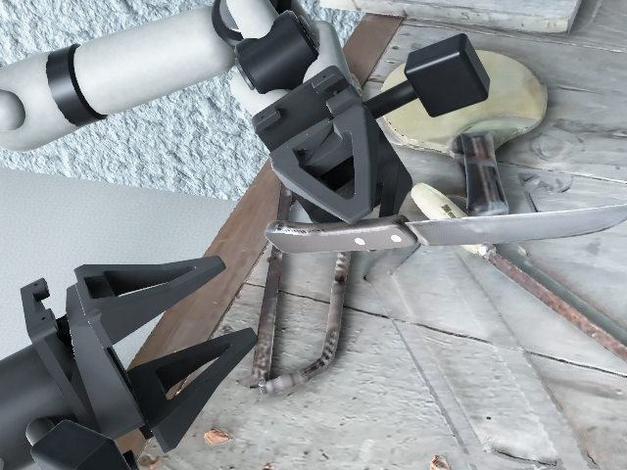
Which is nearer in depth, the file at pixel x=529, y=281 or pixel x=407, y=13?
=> the file at pixel x=529, y=281
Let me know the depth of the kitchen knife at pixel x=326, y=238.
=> 513mm
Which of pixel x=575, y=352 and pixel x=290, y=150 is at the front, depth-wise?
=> pixel x=290, y=150
